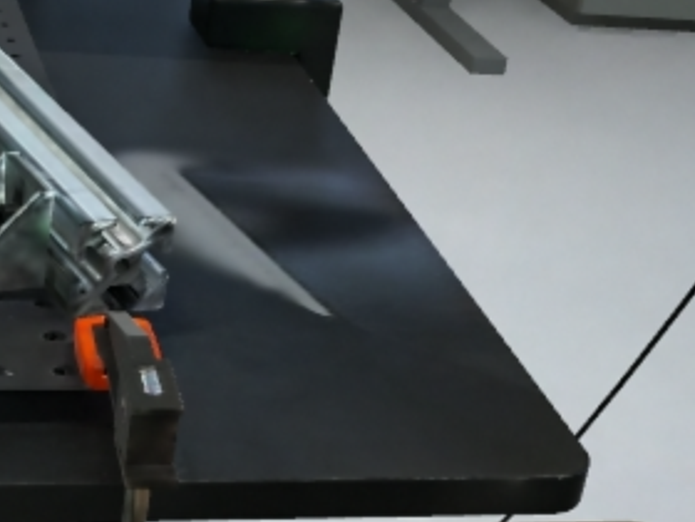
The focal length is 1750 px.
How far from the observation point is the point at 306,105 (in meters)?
0.938

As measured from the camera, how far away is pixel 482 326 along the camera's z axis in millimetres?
726

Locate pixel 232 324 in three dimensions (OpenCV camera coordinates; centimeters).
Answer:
(-4.6, 2.5, 69.1)

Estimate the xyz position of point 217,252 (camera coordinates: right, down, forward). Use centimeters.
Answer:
(-5.6, -0.4, 75.0)

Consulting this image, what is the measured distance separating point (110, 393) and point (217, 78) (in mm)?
395

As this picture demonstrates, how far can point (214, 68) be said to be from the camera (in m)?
0.970

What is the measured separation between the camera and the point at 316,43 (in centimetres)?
101.6

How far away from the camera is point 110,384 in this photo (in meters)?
0.591

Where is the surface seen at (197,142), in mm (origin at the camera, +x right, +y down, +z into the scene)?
(-75, -58, 863)

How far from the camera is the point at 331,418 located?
63.6cm

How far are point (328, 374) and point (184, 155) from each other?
21.5 cm

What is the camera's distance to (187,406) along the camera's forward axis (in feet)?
2.056

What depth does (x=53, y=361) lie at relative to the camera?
0.614m

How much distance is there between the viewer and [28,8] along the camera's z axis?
1.014m
